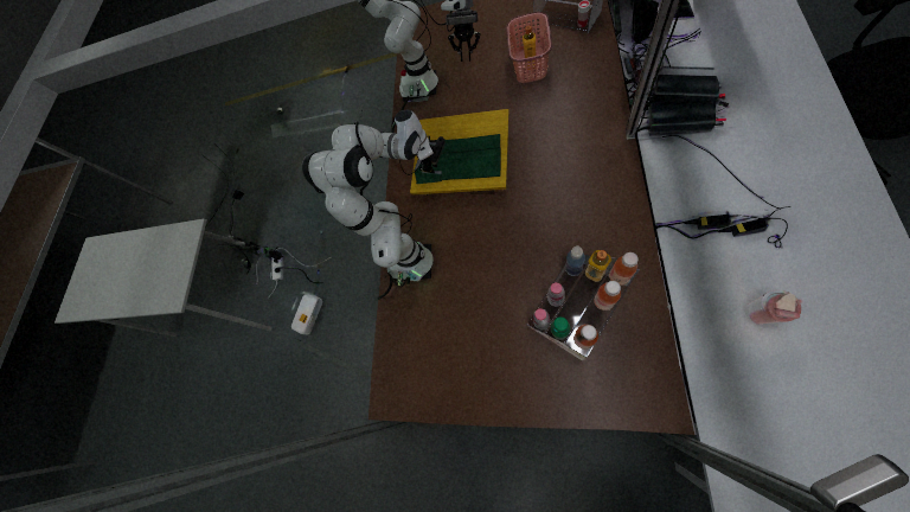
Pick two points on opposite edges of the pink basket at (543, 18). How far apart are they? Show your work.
Actual size ≈ 20.5 cm
Opposite edges: (508, 51), (551, 44)
Size in pixels = √((551 - 508)² + (51 - 44)²) = 44 px
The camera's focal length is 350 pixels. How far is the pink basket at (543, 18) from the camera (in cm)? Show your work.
Distance from the camera = focal length · actual size / size in pixels = 350 · 20.5 / 44 = 163.1 cm
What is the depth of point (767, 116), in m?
1.424
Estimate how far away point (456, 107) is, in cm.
185.8
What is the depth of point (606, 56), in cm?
171.8
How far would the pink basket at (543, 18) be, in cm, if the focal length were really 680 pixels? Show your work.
Distance from the camera = focal length · actual size / size in pixels = 680 · 20.5 / 44 = 316.8 cm
